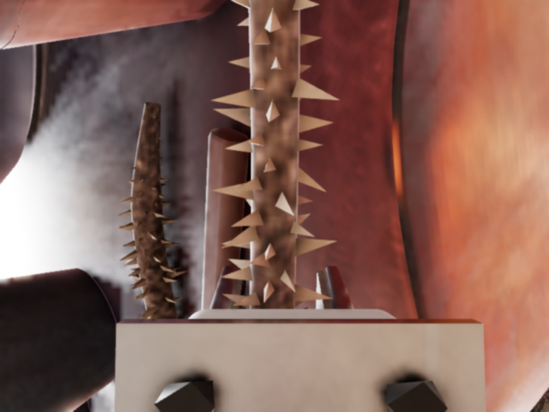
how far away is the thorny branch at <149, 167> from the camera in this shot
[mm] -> 218 mm
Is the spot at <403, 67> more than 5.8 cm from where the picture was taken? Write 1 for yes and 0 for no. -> 1
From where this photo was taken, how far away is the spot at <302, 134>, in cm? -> 16.3 cm
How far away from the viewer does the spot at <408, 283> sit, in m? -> 0.147 m
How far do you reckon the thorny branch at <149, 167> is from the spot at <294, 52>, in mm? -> 135 mm
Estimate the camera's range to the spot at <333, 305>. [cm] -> 12.5 cm
